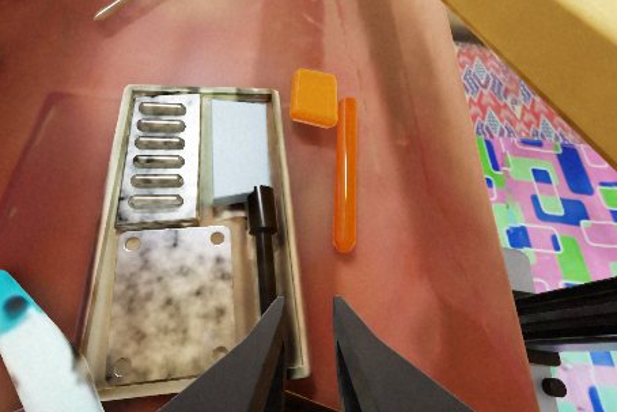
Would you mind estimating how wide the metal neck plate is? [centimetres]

5.1

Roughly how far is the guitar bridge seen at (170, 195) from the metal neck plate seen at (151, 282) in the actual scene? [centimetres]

4.0

